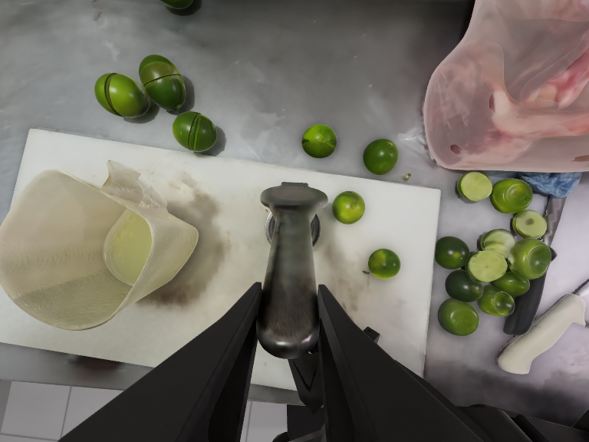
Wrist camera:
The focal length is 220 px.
Input: Find out if the green lime at (343, 212) is farther than 10cm from the camera
Output: Yes
Input: how far away is the silver metal citrus squeezer at (286, 285) from the camera in this shot
Measure in cm. Roughly is fine. Leave out the unit.
Output: 11
Input: Which one's further back, the surface at (153, 2) or the cream container at (73, 237)?
Output: surface at (153, 2)
Input: Let me know whether the surface at (74, 145) is farther from the camera than 70cm.
Output: No
Input: How far away does the halved lime at (475, 187) sit from the point where this was shot, in cm? Roughly is fine. Leave out the unit.
Output: 30
Input: how far away is the surface at (403, 91) from the camera in this shot
Measure in cm. Roughly is fine. Leave out the unit.
Output: 33
Input: I'd like to know which is nearer the camera: the surface at (366, 55) or the surface at (7, 283).
Output: surface at (7, 283)
